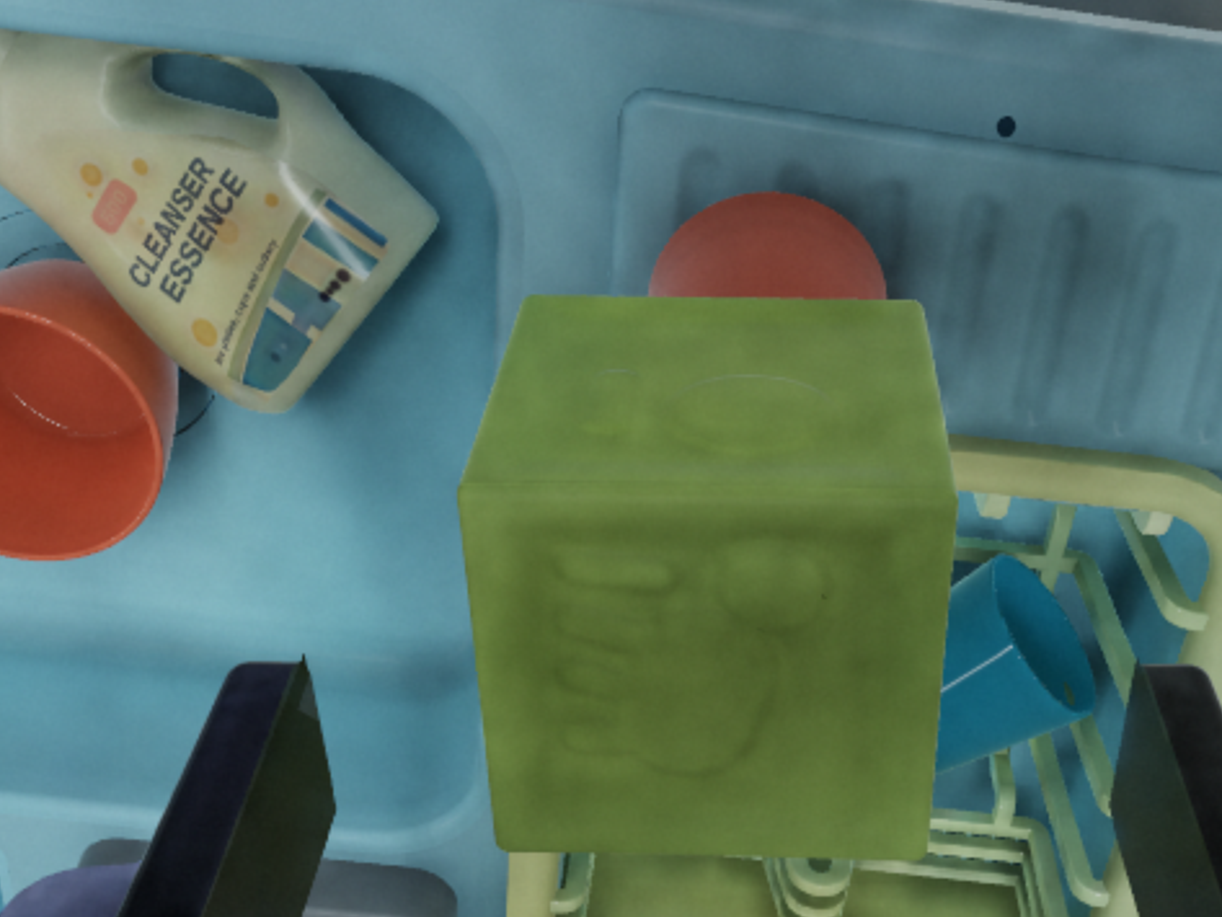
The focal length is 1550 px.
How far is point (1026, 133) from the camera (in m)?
0.251
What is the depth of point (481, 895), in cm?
35.0
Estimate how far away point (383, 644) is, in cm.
38.2
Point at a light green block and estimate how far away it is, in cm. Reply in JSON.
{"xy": [652, 634], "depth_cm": 17.4}
